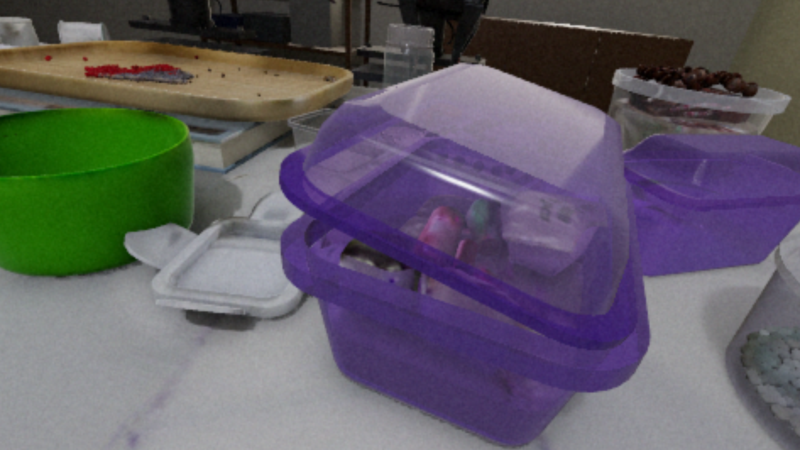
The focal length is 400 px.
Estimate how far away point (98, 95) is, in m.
0.304
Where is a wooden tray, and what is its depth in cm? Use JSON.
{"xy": [31, 68], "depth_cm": 36.6}
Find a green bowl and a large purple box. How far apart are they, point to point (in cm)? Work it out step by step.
Green bowl: pixel (36, 171), depth ≈ 21.2 cm
Large purple box: pixel (518, 186), depth ≈ 8.5 cm
Offset in the image plane ≈ 22.4 cm
Depth offset = 21.2 − 8.5 = 12.7 cm
Total distance = √(offset in the image plane² + depth offset²) = √(22.4² + 12.7²) = 25.7 cm
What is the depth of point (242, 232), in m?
0.212
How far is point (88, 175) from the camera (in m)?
0.153
